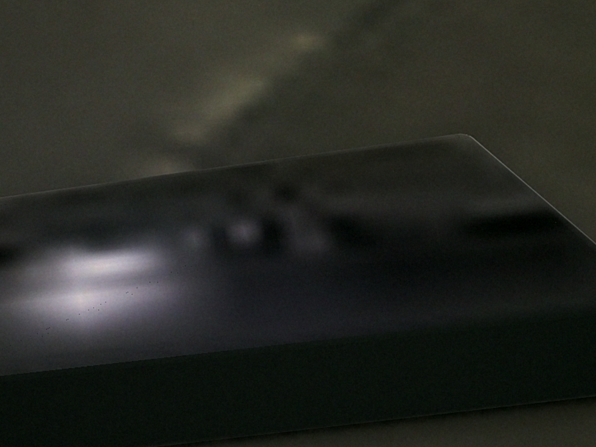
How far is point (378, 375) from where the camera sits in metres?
0.58

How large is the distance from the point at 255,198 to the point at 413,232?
0.111ft

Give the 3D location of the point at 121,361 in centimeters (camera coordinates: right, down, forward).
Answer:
(-3.5, 2.7, 57.1)

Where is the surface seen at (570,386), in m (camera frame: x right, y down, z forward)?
(0.056, 0.034, 0.597)

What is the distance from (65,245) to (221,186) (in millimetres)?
36

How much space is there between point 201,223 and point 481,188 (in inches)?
2.32

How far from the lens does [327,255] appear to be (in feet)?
1.94

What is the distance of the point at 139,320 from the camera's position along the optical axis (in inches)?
22.72

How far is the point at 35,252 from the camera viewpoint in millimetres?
590

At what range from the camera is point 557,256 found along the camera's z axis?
590 mm

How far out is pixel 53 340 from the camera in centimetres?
57.3

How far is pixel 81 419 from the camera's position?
1.906 ft

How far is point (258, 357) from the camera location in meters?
0.58

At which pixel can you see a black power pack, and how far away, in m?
(335, 303), 0.581 m

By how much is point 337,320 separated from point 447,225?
35 mm
